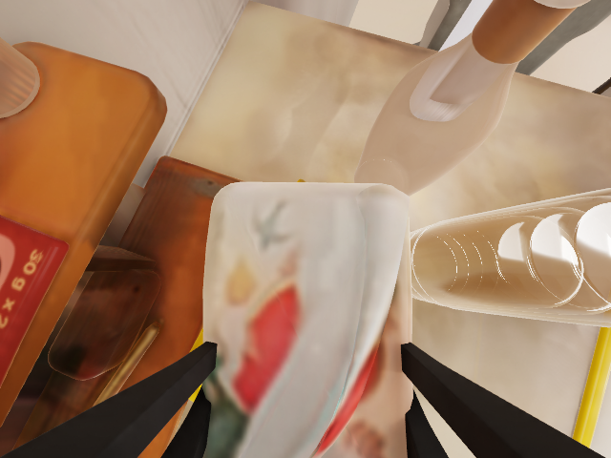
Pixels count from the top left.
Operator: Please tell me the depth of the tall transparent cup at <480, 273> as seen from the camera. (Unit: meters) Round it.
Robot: 0.12 m
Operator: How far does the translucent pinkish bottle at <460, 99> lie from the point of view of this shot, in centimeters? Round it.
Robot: 11 cm
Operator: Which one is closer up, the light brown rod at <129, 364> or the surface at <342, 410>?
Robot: the surface at <342, 410>
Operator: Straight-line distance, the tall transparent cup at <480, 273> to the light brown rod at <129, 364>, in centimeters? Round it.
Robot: 30 cm
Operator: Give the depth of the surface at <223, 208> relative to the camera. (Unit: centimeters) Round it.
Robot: 9 cm
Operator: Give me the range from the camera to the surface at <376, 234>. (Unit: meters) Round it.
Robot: 0.08 m
